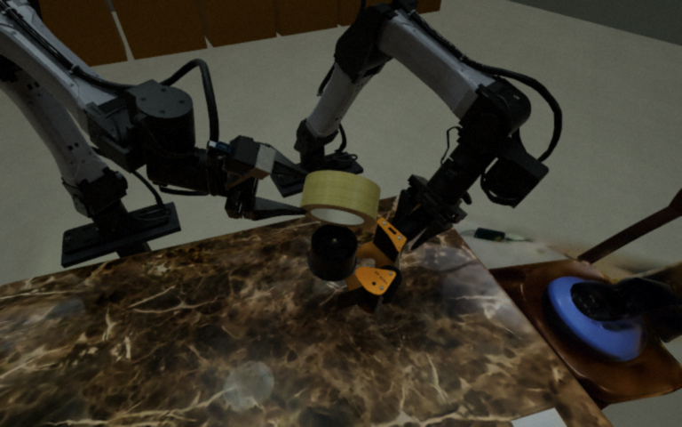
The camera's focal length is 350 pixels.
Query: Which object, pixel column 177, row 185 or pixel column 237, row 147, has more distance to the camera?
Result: Pixel column 177, row 185 sits farther back.
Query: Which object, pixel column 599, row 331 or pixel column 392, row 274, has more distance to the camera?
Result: Pixel column 599, row 331 sits farther back.
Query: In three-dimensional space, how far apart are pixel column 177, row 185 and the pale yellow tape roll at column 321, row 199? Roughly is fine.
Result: Roughly 19 centimetres in a straight line.
